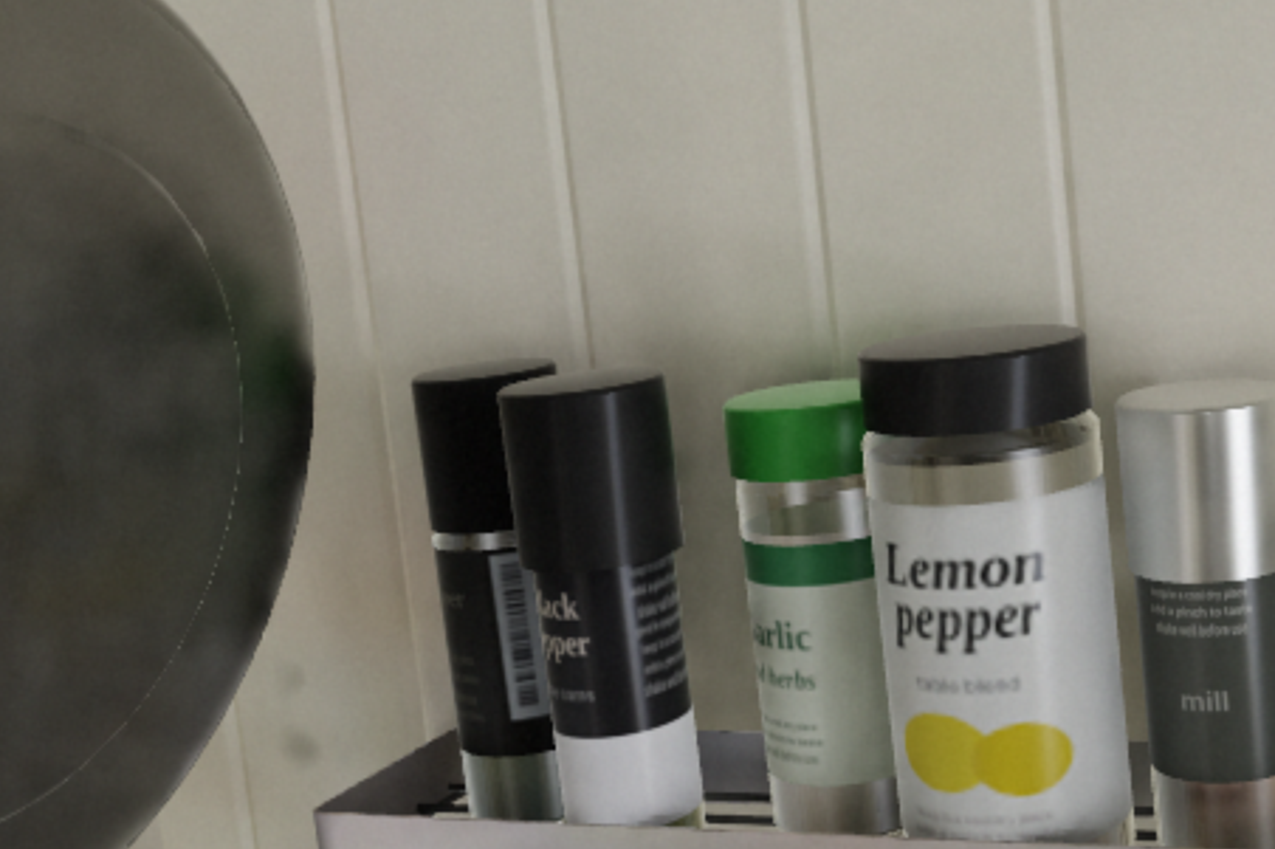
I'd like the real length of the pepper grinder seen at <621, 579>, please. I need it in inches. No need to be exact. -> I'd put the pepper grinder seen at <621, 579> at 5 inches.
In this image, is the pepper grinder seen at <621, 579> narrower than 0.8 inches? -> No
